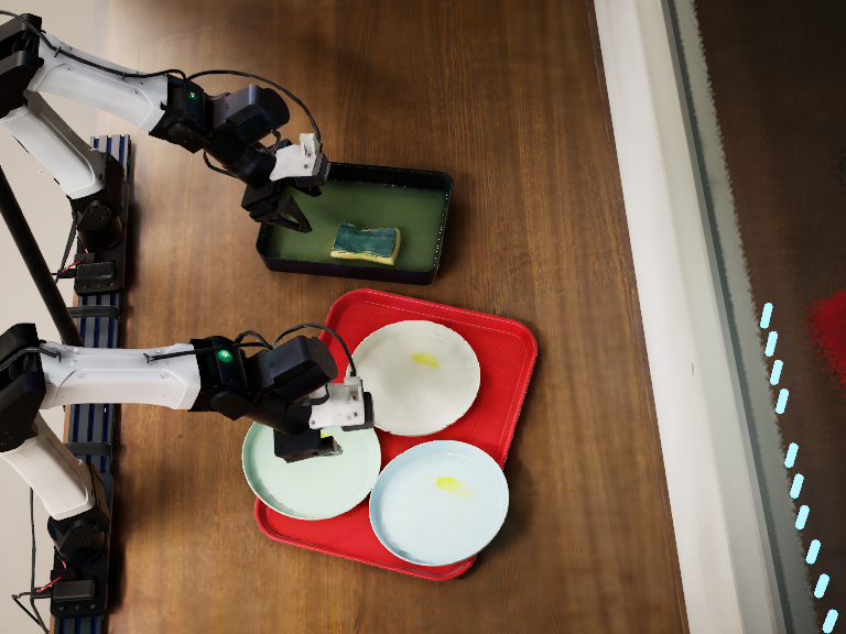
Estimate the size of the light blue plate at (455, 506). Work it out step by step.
Physical span ≈ 18.1 cm
Edge pixels: (391, 551), (487, 454)
Span in pixels = √((487 − 391)² + (551 − 454)²) = 136 px
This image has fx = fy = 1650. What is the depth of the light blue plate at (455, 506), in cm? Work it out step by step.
Distance from the camera = focal length × physical span / span in pixels = 1650 × 18.1 / 136 = 219.6 cm
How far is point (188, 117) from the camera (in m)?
2.163
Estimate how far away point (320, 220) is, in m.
2.436
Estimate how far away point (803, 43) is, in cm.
140.2
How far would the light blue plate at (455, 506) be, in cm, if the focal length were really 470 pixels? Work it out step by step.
Distance from the camera = focal length × physical span / span in pixels = 470 × 18.1 / 136 = 62.6 cm
